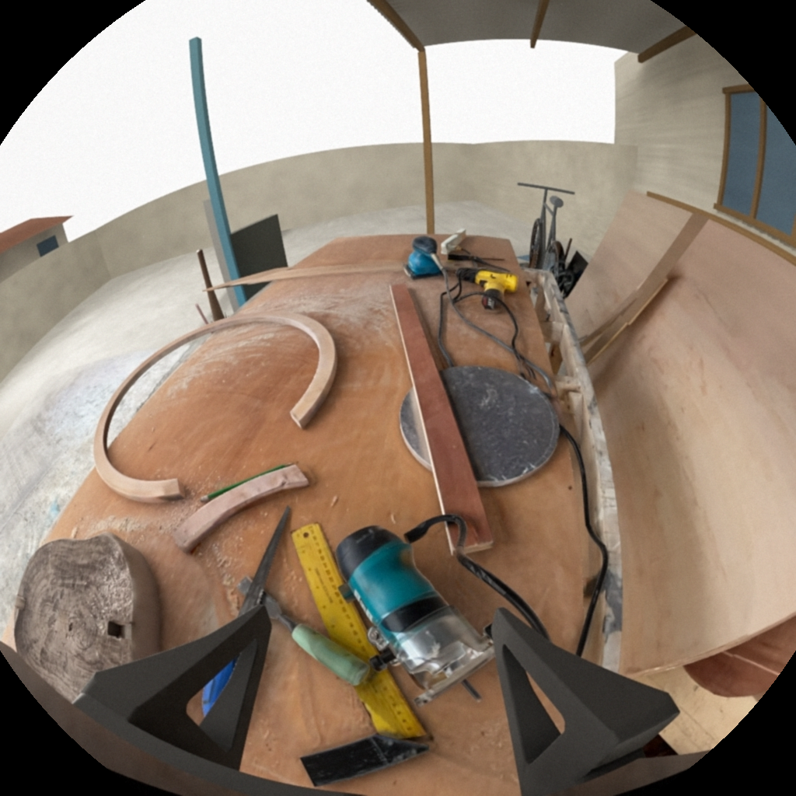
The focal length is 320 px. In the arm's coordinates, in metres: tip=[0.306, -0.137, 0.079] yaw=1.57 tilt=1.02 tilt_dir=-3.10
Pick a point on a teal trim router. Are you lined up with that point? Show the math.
Teal trim router: at (447, 647)
Going straight down, the gripper lands at: (401, 652)
Offset right in the image ≈ 0.038 m
Offset up in the image ≈ 0.002 m
Image right, in the arm's axes = (cos(yaw), sin(yaw)) = (cos(1.57), sin(1.57)) = (0.001, 1.000)
Image up, in the arm's axes = (-sin(yaw), cos(yaw)) = (-1.000, 0.001)
Move = offset right · image right + offset up · image up = 0.038 · (0.001, 1.000) + 0.002 · (-1.000, 0.001) = (-0.002, 0.038) m
Goal = tip + move = (0.306, -0.137) + (-0.002, 0.038) = (0.304, -0.099) m
Distance to move = √((-0.002)² + 0.038²) = 0.038 m
Lined up (within 0.02 m)? 0.038 ≥ 0.02, so no
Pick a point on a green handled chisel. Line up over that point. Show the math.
Green handled chisel: at (342, 665)
Going straight down, the gripper lands at: (401, 652)
Offset right in the image ≈ -0.057 m
Offset up in the image ≈ -0.013 m
Image right, in the arm's axes = (cos(yaw), sin(yaw)) = (cos(1.57), sin(1.57)) = (0.001, 1.000)
Image up, in the arm's axes = (-sin(yaw), cos(yaw)) = (-1.000, 0.001)
Move = offset right · image right + offset up · image up = -0.057 · (0.001, 1.000) + (-0.013) · (-1.000, 0.001) = (0.013, -0.057) m
Goal = tip + move = (0.306, -0.137) + (0.013, -0.057) = (0.319, -0.194) m
Distance to move = √(0.013² + (-0.057)²) = 0.058 m
Lined up to begin with (within 0.02 m)? 0.058 ≥ 0.02, so no
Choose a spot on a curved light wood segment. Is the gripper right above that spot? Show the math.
Curved light wood segment: at (255, 494)
Going straight down, the gripper lands at: (401, 652)
Offset right in the image ≈ -0.201 m
Offset up in the image ≈ 0.194 m
Image right, in the arm's axes = (cos(yaw), sin(yaw)) = (cos(1.57), sin(1.57)) = (0.001, 1.000)
Image up, in the arm's axes = (-sin(yaw), cos(yaw)) = (-1.000, 0.001)
Move = offset right · image right + offset up · image up = -0.201 · (0.001, 1.000) + 0.194 · (-1.000, 0.001) = (-0.194, -0.201) m
Goal = tip + move = (0.306, -0.137) + (-0.194, -0.201) = (0.112, -0.338) m
Distance to move = √((-0.194)² + (-0.201)²) = 0.279 m
Lined up (within 0.02 m)? 0.279 ≥ 0.02, so no
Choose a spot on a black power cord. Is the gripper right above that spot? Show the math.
Black power cord: at (528, 610)
Going straight down, the gripper lands at: (401, 652)
Offset right in the image ≈ 0.089 m
Offset up in the image ≈ 0.016 m
Image right, in the arm's axes = (cos(yaw), sin(yaw)) = (cos(1.57), sin(1.57)) = (0.001, 1.000)
Image up, in the arm's axes = (-sin(yaw), cos(yaw)) = (-1.000, 0.001)
Move = offset right · image right + offset up · image up = 0.089 · (0.001, 1.000) + 0.016 · (-1.000, 0.001) = (-0.016, 0.089) m
Goal = tip + move = (0.306, -0.137) + (-0.016, 0.089) = (0.290, -0.048) m
Distance to move = √((-0.016)² + 0.089²) = 0.090 m
Lined up (within 0.02 m)? 0.090 ≥ 0.02, so no
